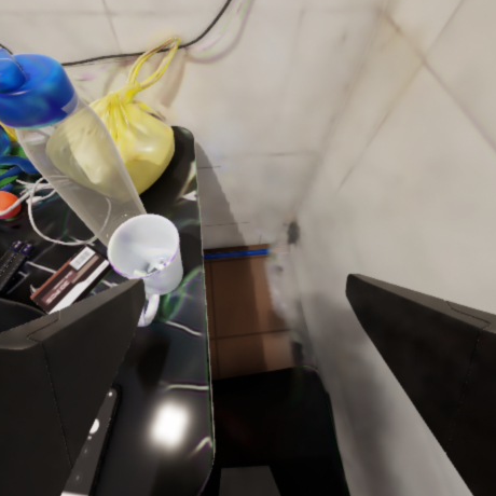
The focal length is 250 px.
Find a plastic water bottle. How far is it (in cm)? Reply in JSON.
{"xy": [92, 156], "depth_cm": 23.6}
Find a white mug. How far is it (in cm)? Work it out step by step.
Location: (151, 245)
Opposite edges: (130, 218), (165, 294)
Span in the image = √((165 − 130)² + (294 − 218)²) = 84 px
Physical span ≈ 11.3 cm
Distance = focal length × physical span / span in the image = 250 × 11.3 / 84 = 33.6 cm
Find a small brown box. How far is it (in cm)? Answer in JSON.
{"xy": [79, 272], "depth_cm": 35.4}
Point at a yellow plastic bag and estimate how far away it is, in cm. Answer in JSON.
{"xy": [120, 112], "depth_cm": 39.2}
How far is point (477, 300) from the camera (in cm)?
29.9
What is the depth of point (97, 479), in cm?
25.9
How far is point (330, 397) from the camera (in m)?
0.781
